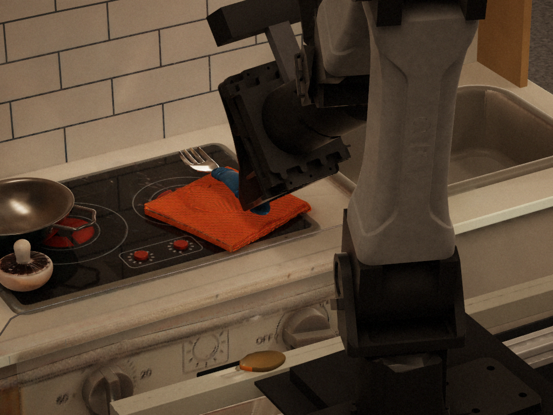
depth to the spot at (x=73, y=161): 1.8 metres.
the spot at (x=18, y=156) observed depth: 1.7 metres.
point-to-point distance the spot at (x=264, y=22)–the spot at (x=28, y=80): 0.3 metres.
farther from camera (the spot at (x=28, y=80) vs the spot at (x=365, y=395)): The spot at (x=28, y=80).
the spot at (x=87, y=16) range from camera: 1.7 metres.
